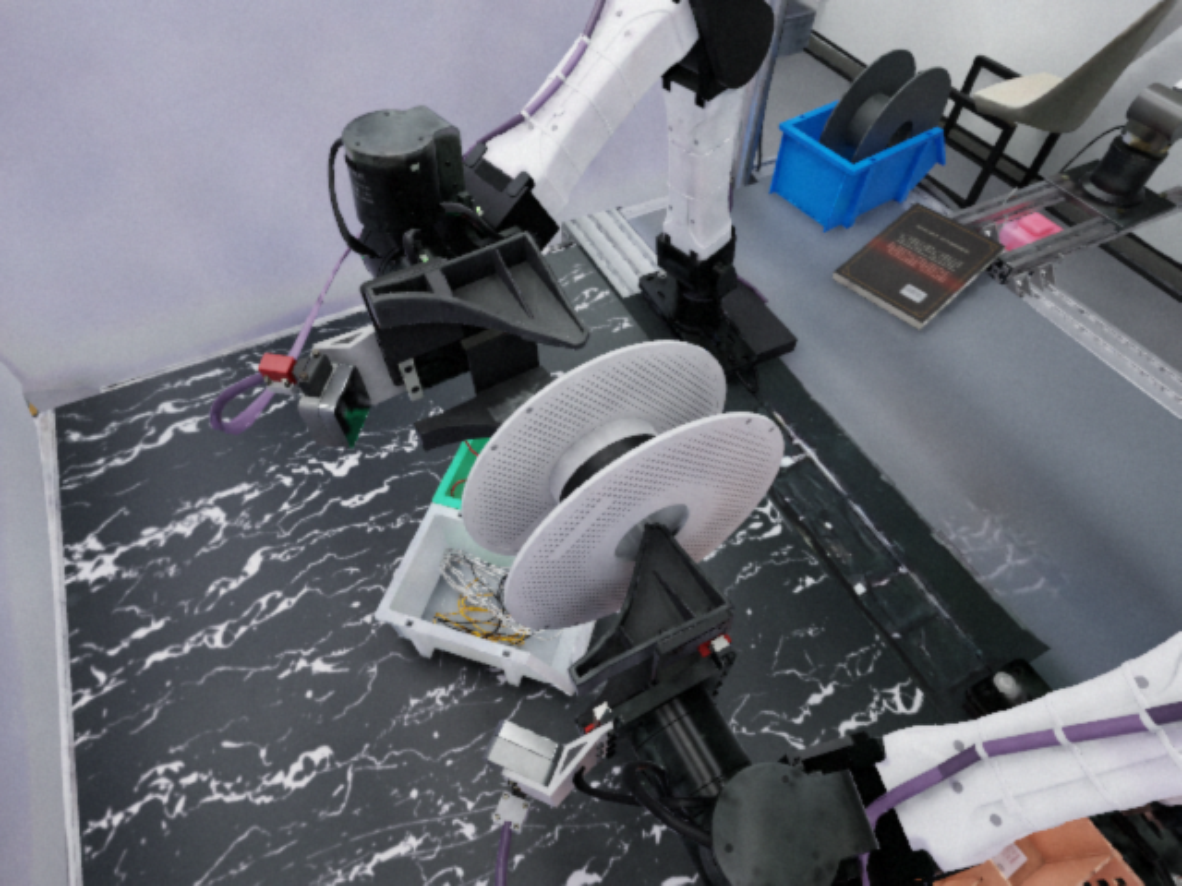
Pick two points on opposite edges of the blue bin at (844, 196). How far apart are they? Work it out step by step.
Real size ≈ 22.5 cm
Edges: (777, 151), (912, 188)
Apparent size = √((912 − 777)² + (188 − 151)²) = 140 px
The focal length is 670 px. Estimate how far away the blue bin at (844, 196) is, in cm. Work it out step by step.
Distance = focal length × real size ÷ apparent size = 670 × 22.5 ÷ 140 = 107.7 cm
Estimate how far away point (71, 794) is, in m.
0.588
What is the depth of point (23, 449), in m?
0.765
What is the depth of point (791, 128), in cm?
99.7
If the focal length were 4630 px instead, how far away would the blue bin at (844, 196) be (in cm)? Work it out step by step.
Distance = focal length × real size ÷ apparent size = 4630 × 22.5 ÷ 140 = 744.1 cm
